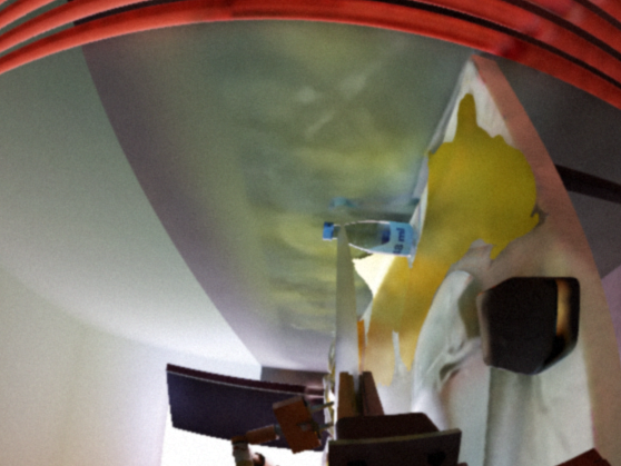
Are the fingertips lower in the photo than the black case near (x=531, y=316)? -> Yes.
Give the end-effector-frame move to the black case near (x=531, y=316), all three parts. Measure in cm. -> Right by 11.4 centimetres, up by 1.7 centimetres and forward by 2.4 centimetres.
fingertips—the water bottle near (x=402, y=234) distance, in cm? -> Approximately 37.9 centimetres.
